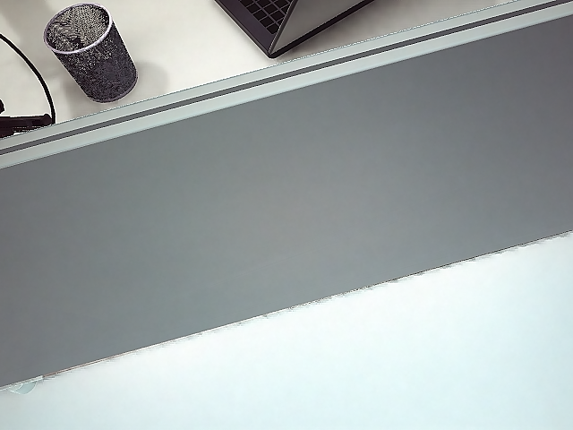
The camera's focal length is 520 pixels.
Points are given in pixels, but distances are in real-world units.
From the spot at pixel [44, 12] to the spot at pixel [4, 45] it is 8.2 cm.
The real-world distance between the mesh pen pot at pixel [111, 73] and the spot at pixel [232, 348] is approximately 40.0 cm.
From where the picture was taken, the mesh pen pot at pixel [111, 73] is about 68.6 cm away.
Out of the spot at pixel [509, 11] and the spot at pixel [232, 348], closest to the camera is the spot at pixel [509, 11].
